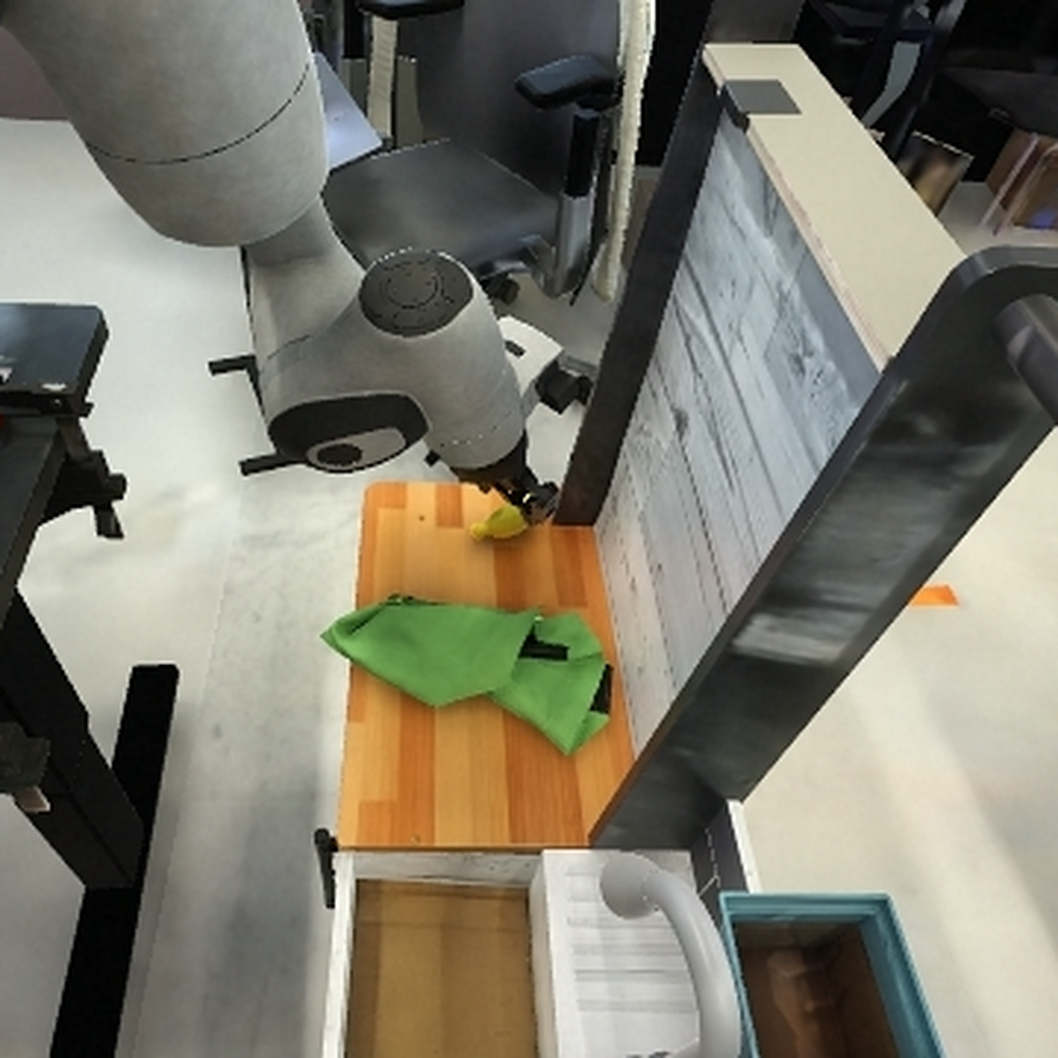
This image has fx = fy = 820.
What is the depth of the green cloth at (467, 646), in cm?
73.4
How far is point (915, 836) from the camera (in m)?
1.26
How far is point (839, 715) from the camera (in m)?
1.39
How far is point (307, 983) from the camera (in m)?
1.08
